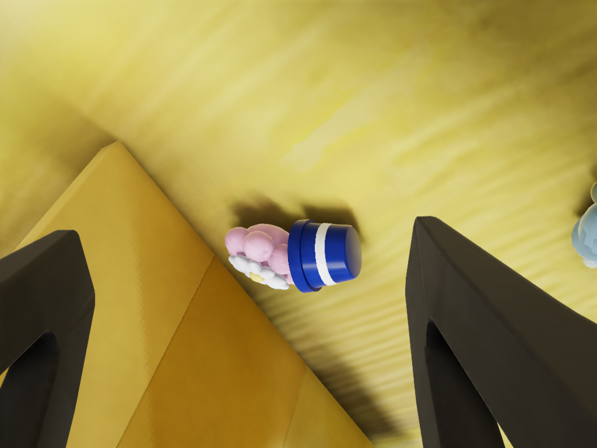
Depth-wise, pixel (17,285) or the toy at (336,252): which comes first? Pixel (17,285) is nearer.
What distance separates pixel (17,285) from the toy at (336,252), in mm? 117mm
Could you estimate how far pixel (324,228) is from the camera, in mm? Close to 182mm.
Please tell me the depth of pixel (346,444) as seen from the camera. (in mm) 260mm or so.
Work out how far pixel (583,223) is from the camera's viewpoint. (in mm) Around 155mm.
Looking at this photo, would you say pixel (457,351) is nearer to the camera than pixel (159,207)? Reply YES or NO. YES
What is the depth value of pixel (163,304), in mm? It's about 191mm away.
